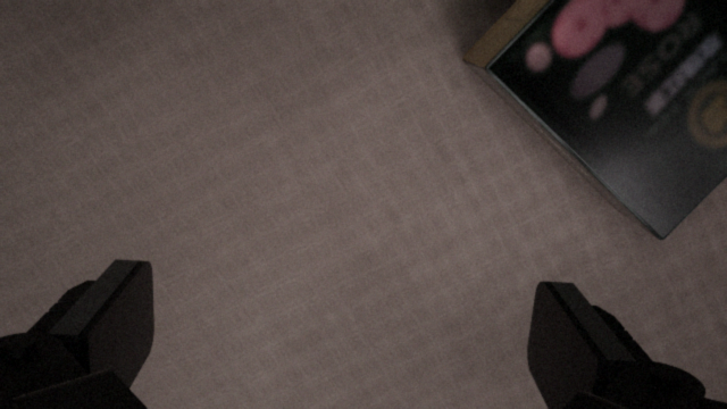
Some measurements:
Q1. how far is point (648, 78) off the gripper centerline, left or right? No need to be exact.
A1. 10 centimeters right.

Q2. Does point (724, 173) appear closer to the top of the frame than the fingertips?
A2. Yes.

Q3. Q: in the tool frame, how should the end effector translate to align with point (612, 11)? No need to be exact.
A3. 8 centimeters right; 6 centimeters up.

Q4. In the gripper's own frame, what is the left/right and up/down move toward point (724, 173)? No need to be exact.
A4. 13 centimeters right; 1 centimeter up.

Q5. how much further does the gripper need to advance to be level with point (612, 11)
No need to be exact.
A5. 8 centimeters.

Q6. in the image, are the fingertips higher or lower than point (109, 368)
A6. The fingertips are higher in the image.

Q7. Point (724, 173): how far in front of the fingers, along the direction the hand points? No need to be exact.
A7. 8 centimeters.

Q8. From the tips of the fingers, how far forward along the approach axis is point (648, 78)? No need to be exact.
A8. 8 centimeters.

